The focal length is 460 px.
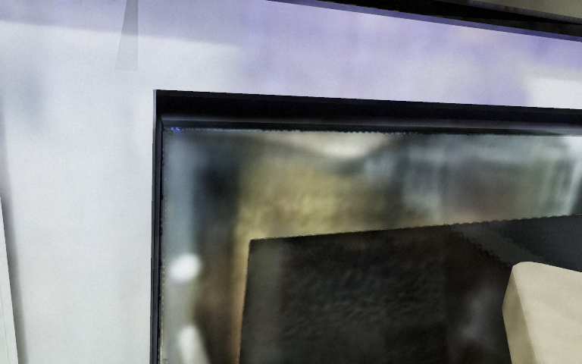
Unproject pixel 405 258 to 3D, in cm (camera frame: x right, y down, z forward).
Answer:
(7.5, 5.0, 29.7)

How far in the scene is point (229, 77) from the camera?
0.700 ft

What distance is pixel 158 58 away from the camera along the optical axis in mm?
198

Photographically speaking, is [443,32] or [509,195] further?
[509,195]

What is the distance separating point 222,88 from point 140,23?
0.146 feet

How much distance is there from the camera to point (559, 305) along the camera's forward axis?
0.571 feet

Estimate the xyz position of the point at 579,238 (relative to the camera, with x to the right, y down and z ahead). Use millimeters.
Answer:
(228, 45, 360)

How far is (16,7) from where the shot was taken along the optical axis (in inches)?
6.80

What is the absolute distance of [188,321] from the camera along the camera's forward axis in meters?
0.248

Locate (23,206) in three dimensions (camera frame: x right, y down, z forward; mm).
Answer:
(-117, 11, 199)

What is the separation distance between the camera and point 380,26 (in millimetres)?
233

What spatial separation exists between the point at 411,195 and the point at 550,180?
0.383 feet

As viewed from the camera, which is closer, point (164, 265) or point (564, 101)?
point (164, 265)

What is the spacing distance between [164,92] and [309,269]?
13.1 cm

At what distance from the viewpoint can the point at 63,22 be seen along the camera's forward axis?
0.591 ft

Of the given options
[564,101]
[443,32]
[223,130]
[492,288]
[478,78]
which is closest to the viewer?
[223,130]

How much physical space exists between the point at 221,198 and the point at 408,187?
0.114 meters

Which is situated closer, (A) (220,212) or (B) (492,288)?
(A) (220,212)

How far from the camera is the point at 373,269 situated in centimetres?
29.0

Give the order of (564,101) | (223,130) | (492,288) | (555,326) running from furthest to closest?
(492,288)
(564,101)
(223,130)
(555,326)

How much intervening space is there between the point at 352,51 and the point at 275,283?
136mm

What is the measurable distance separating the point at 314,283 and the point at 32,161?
16.4cm

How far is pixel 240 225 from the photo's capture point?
0.239m
